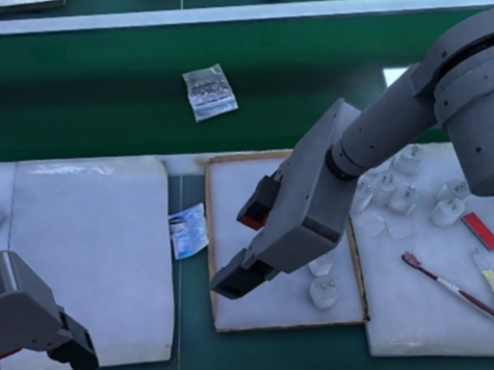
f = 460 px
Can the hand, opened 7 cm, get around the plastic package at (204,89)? no
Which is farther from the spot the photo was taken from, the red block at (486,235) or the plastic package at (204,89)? plastic package
